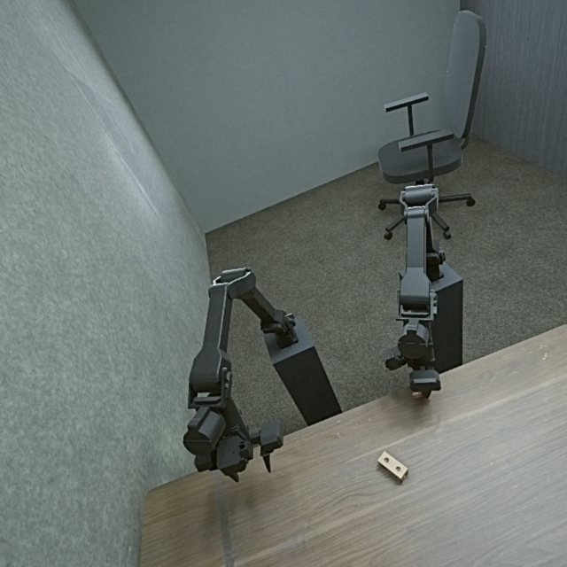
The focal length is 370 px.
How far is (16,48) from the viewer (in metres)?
1.286

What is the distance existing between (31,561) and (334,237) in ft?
7.855

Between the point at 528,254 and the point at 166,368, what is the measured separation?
1986 mm

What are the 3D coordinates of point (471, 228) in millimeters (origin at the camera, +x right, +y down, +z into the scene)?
(1193, -351, 2365)

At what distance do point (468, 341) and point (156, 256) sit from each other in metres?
1.582

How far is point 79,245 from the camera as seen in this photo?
3.837ft

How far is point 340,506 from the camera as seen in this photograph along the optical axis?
0.807m

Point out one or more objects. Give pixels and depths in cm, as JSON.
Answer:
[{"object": "wooden block", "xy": [401, 471], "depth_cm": 79.4}]

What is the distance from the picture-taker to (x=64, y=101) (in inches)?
59.11

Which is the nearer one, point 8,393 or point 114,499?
point 8,393

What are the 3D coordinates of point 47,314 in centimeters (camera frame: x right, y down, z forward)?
(-56.8, 7.6, 89.9)

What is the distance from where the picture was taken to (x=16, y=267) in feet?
2.820

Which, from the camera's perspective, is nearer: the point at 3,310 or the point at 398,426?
the point at 3,310

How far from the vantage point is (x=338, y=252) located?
2597mm

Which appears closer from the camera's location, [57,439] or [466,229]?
[57,439]

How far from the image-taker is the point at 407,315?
80.6cm

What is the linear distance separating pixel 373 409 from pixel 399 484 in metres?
0.178

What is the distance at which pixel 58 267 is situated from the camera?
1.021m
